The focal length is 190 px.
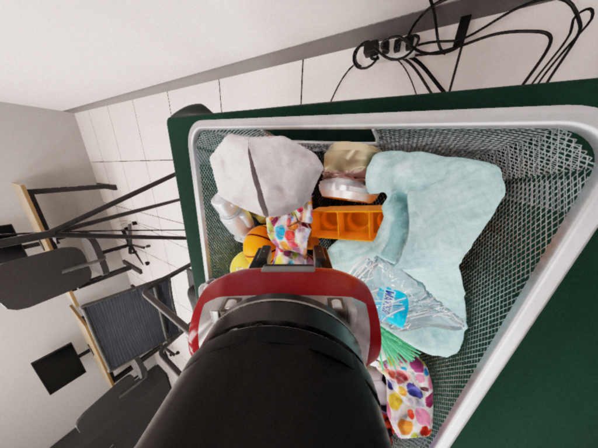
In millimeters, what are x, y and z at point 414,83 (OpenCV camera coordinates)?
(446, -543, 715)

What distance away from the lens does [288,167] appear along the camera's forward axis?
0.444 feet

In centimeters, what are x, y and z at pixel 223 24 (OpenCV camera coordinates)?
(-28.1, -74.4, 68.9)

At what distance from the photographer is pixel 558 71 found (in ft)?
1.797

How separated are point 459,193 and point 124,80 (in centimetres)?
202.7

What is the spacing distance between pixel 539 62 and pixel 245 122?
3.104 ft

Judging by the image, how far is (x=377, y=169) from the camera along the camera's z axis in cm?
15.2

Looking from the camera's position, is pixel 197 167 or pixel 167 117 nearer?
pixel 197 167

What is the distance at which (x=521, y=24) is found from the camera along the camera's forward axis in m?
0.558

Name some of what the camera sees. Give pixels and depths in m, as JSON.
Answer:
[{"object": "mesh bin", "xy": [576, 238], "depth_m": 0.092}]

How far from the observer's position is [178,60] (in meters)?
0.979

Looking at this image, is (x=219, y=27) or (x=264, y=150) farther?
(x=219, y=27)

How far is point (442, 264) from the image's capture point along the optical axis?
13.3 centimetres

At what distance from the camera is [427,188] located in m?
0.128

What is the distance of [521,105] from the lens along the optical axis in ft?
0.455

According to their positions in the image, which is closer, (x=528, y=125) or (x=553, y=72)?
(x=528, y=125)

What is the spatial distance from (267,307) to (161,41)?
126.2 cm

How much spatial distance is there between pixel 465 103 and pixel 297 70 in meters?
1.024
